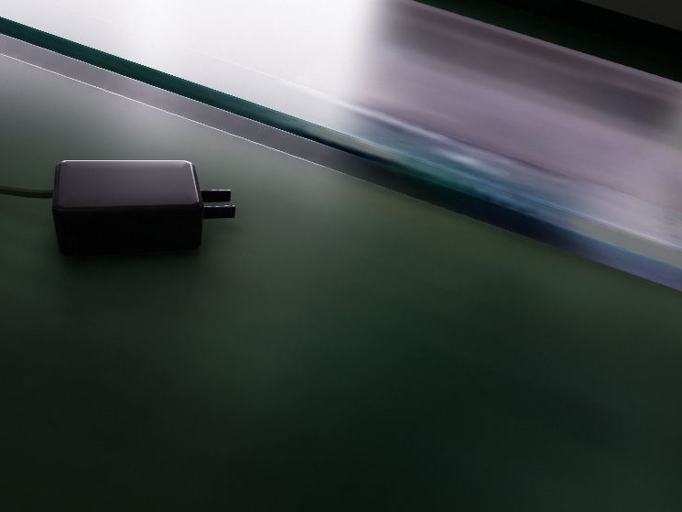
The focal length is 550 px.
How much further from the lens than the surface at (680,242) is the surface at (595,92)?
17.8 cm
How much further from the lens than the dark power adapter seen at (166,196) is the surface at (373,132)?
12.2 cm
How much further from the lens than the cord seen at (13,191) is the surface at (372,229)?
6.5 cm
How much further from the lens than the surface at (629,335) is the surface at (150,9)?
17.4 cm
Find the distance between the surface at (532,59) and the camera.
55.0 cm
